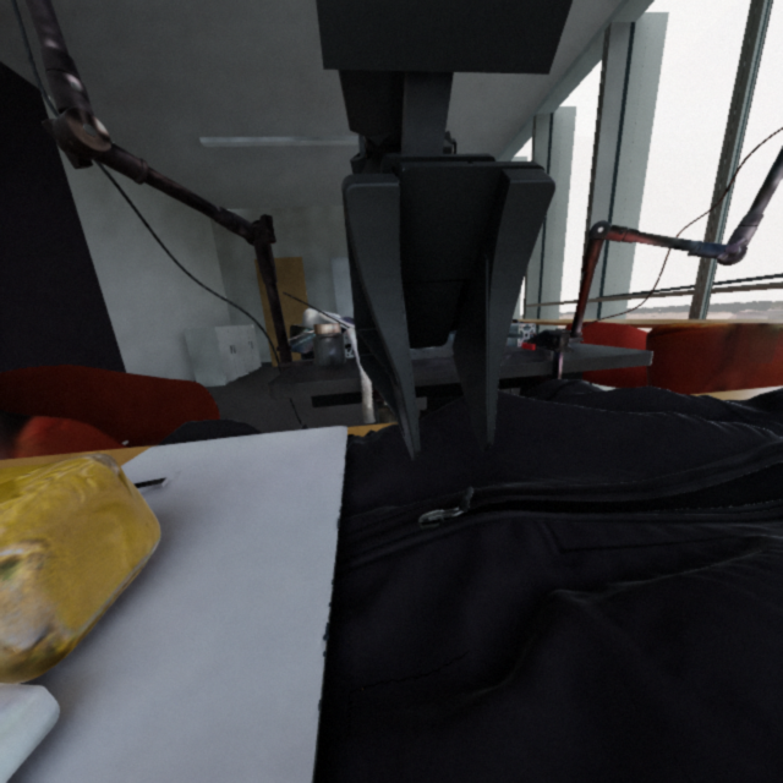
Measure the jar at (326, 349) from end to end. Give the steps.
Physical size ≈ 5.6 cm
Edges: (313, 351), (344, 347)
Apparent size = √((344 - 313)² + (351 - 347)²) = 31 px
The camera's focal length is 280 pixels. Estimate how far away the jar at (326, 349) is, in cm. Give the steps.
Distance from the camera = focal length × physical size / apparent size = 280 × 5.6 / 31 = 50.6 cm
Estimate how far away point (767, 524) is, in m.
0.15
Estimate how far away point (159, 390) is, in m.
1.37
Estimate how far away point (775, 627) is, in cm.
8.7
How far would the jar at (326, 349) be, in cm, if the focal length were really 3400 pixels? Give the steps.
Distance from the camera = focal length × physical size / apparent size = 3400 × 5.6 / 31 = 614.2 cm
